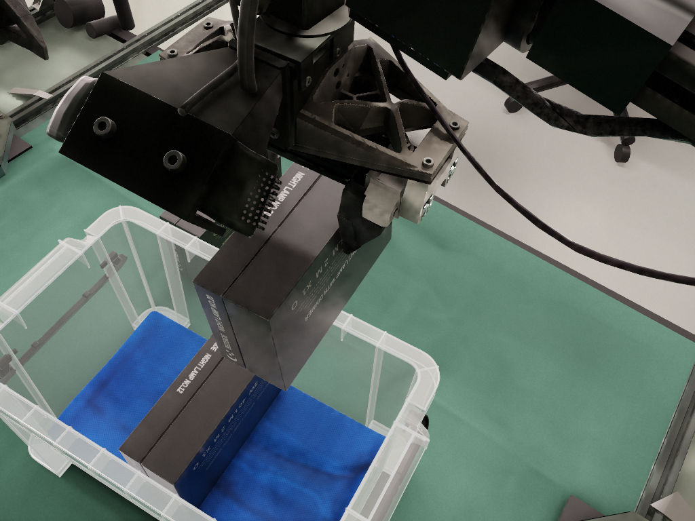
Input: please estimate depth for the point at <388, 106>
Output: 287 mm
Input: How far away from the viewer does the point at <184, 224> sit?
Output: 638 mm
Input: How far is the point at <659, 428> from where the picture was taken?
Output: 627 mm
Input: Give me the depth of the point at <489, 458>.
Output: 599 mm
Input: Could you work out the distance between the point at <558, 108> and the point at <388, 106>?
Output: 93 mm
